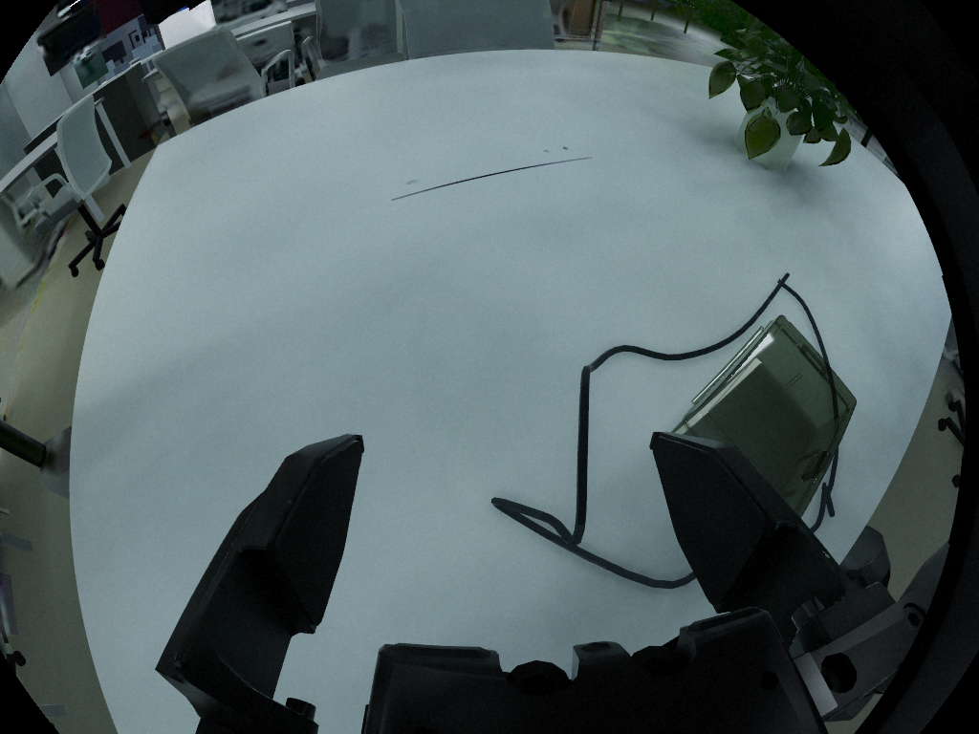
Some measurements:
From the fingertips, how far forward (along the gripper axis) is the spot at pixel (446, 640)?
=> About 3.3 cm.
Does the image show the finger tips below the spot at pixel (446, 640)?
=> No.
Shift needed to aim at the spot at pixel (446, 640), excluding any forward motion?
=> 3.4 cm left and 17.9 cm down, then it's aligned.
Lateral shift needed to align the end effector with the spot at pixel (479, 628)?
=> Close to 1.3 cm left.
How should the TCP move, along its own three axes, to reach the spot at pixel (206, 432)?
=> I'd say 24.4 cm left, 9.3 cm down and 13.8 cm forward.
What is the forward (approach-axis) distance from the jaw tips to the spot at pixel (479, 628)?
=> Roughly 4.1 cm.
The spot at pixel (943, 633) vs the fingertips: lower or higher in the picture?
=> The spot at pixel (943, 633) is lower in the picture.
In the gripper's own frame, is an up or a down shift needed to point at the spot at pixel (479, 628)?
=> In the end effector's frame, the vertical direction toward the spot at pixel (479, 628) is down.
